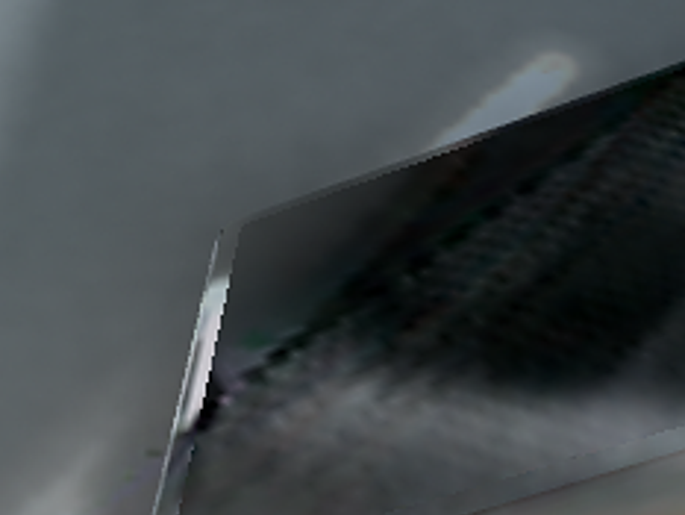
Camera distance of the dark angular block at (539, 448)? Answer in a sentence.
The photo places the dark angular block at (539, 448) at a depth of 6 inches.

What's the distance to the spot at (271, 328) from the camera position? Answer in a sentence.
From the lens, the spot at (271, 328) is about 6 inches away.

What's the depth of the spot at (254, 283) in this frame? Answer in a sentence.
Seen from the camera, the spot at (254, 283) lies at a depth of 6 inches.

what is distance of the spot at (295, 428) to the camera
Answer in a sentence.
The distance between the camera and the spot at (295, 428) comes out to 6 inches.

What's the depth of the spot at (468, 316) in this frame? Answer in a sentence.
Judging by eye, the spot at (468, 316) is 6 inches from the camera.

